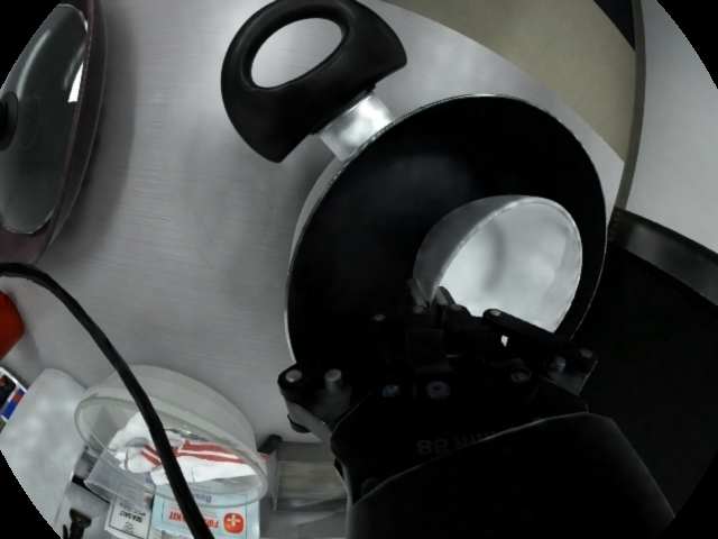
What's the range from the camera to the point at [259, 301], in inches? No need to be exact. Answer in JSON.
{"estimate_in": 9}

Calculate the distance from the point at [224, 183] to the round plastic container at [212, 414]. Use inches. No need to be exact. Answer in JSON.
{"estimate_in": 9}

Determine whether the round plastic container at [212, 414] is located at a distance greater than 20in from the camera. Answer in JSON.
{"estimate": false}

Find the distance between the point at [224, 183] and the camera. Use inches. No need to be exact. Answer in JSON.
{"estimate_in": 8}

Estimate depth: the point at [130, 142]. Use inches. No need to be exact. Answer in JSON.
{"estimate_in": 6}

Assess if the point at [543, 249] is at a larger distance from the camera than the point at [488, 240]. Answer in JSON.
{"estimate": false}

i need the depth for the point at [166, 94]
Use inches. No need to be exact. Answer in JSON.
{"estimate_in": 6}

